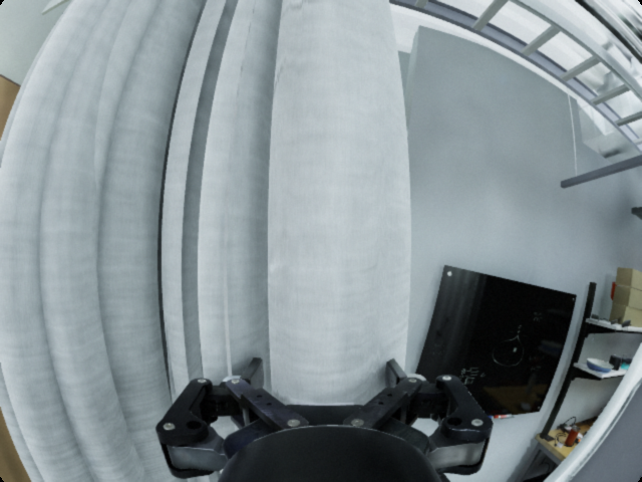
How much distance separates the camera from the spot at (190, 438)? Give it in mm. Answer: approximately 80 mm
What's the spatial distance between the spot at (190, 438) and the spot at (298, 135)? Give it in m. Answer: approximately 0.155 m
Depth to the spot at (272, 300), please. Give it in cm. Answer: approximately 15.7 cm
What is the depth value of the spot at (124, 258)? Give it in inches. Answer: approximately 6.6 in
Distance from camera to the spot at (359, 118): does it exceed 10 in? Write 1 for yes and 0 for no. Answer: 0
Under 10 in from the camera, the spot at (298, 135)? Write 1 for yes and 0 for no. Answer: 1
